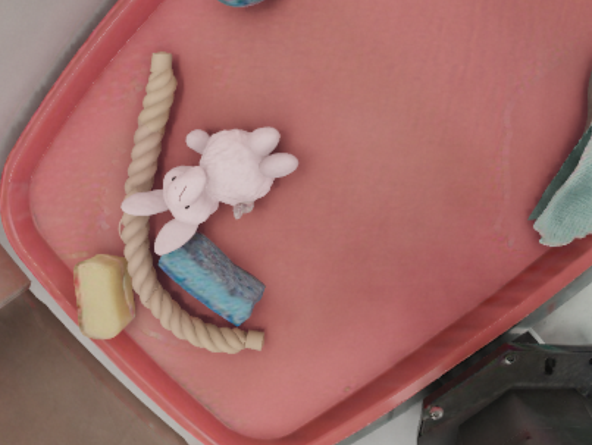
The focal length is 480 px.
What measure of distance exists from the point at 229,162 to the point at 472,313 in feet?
0.563

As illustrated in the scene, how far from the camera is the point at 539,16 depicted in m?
0.230

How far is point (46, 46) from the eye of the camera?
252 millimetres

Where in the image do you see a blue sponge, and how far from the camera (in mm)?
(188, 263), 286 mm

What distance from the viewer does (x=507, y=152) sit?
25.5 centimetres

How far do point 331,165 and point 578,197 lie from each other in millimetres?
143

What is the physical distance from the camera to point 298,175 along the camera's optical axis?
0.920 feet

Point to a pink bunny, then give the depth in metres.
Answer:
(190, 190), 0.248 metres

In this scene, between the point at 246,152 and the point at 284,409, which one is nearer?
the point at 246,152

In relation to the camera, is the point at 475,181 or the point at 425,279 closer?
the point at 475,181

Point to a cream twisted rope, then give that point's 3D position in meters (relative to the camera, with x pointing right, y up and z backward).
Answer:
(140, 234), at (-0.097, -0.007, -0.291)

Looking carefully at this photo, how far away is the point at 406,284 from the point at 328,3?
0.171 metres

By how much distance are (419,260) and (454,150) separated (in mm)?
69

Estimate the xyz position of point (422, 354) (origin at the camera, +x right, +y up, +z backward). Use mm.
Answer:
(80, -84, -293)

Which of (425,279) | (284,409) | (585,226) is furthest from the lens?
(284,409)

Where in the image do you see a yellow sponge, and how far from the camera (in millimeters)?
(109,309), 295 millimeters

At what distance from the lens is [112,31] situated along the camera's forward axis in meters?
0.263

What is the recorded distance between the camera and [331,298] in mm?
299

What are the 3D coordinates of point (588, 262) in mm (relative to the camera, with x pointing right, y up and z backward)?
(171, -22, -247)

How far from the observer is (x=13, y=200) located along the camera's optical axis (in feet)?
1.014

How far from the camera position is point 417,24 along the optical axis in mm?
245
